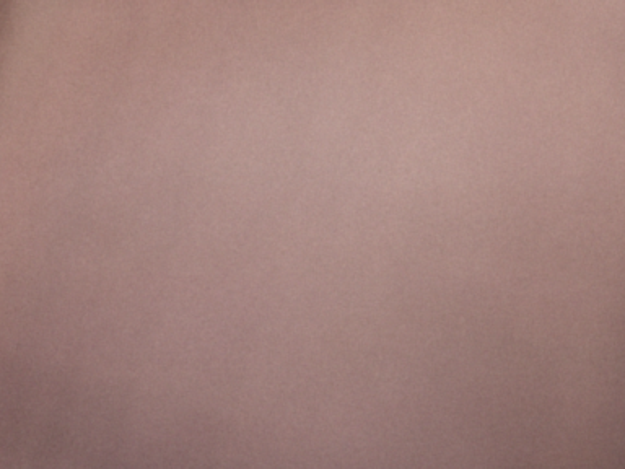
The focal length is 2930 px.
is the camera less than 40cm away from the spot at [176, 259]
A. No
B. Yes
=> A.
does the spot at [83, 401] sit further than 100cm away from the lens
A. No
B. Yes
=> A.
How far into the scene is the spot at [145, 287], counting from the camera?
A. 117.9cm
B. 35.2cm
C. 64.4cm
=> C.
Range to the spot at [394, 33]?
A. 33.0cm
B. 66.0cm
C. 46.6cm
=> B.
Using depth, how far is the spot at [41, 109] from the spot at [469, 367]?
A. 11.1cm
B. 38.1cm
C. 20.6cm
D. 70.4cm
=> A.
Depth of the spot at [41, 109] from the viewer?
A. 21.3cm
B. 65.3cm
C. 37.3cm
=> B.
